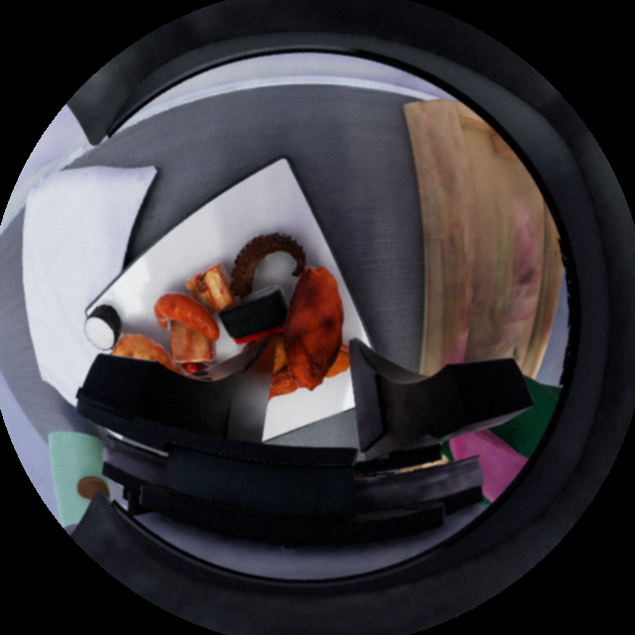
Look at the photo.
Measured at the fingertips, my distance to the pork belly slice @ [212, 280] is 7.7 cm.
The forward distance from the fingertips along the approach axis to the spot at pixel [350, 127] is 11.6 cm.
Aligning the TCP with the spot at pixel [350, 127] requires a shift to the right.
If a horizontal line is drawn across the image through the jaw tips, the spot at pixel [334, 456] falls below it.
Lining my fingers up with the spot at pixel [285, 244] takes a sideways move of 1.7 cm left.
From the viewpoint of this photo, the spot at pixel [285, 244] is 13.8 cm away.
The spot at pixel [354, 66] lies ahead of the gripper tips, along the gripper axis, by 16.4 cm.
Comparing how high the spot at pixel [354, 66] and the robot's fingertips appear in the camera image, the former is higher.
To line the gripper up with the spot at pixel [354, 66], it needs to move 3.8 cm right.
